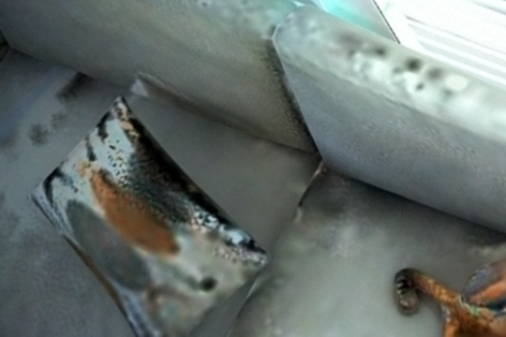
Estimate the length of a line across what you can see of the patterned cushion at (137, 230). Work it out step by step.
Actual size ≈ 25.8 cm
Edges: (92, 273), (192, 180)
Size in the image = √((192 − 92)² + (273 − 180)²) = 137 px
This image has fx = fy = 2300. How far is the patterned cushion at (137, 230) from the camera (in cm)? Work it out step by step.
Distance from the camera = focal length × actual size ÷ size in the image = 2300 × 25.8 ÷ 137 = 433.1 cm
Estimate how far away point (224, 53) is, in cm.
421.8
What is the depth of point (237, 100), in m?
4.340
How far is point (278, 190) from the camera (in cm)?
440.1
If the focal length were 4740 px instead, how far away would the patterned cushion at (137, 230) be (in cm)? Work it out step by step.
Distance from the camera = focal length × actual size ÷ size in the image = 4740 × 25.8 ÷ 137 = 892.6 cm
